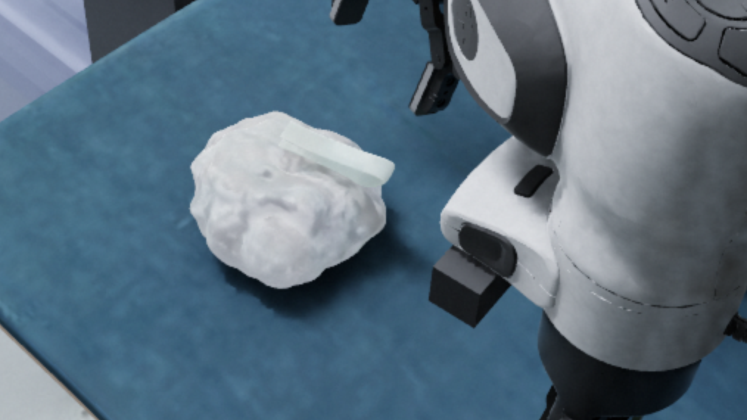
How far does the loofah lie from the point of view of this shot? Answer: 87.5 cm.
How wide is the loofah, for grasping purposes? Answer: 12.0 cm.
